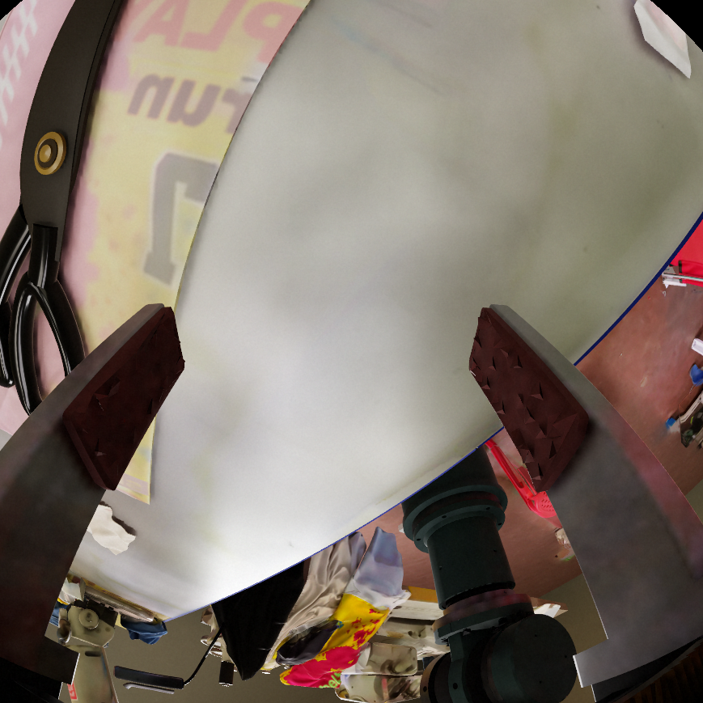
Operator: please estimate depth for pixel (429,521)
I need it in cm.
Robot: I'd say 38.5 centimetres.
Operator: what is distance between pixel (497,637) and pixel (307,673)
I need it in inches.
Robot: It's about 19.0 inches.
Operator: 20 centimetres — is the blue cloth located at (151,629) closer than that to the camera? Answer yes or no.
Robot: no
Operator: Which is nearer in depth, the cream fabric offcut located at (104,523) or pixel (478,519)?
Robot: The cream fabric offcut located at (104,523), it seems.
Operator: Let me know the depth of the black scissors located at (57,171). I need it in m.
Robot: I'd say 0.078 metres.
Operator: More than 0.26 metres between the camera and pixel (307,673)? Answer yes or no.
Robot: yes
